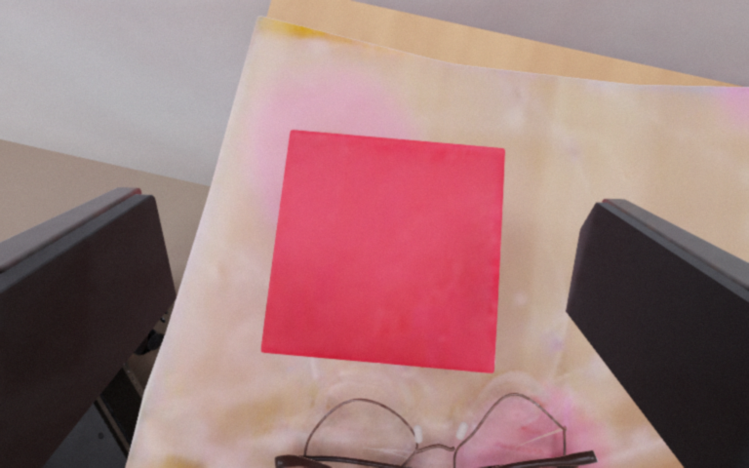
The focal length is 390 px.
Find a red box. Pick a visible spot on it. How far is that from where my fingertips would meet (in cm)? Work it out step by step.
Where the fingertips would meet: at (372, 253), depth ≈ 7.6 cm
Red box: at (347, 253), depth ≈ 11.3 cm
Ahead = object depth - fingertip depth = 11.3 - 7.6 = 3.7 cm
Right of the fingertips ≈ -0.7 cm
Down from the fingertips ≈ 0.2 cm
Straight-line distance = √(ahead² + right² + down²) = √(3.7² + (-0.7)² + 0.2²) = 3.8 cm
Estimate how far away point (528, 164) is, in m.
0.213
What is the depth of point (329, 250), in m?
0.113
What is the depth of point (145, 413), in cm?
19.2
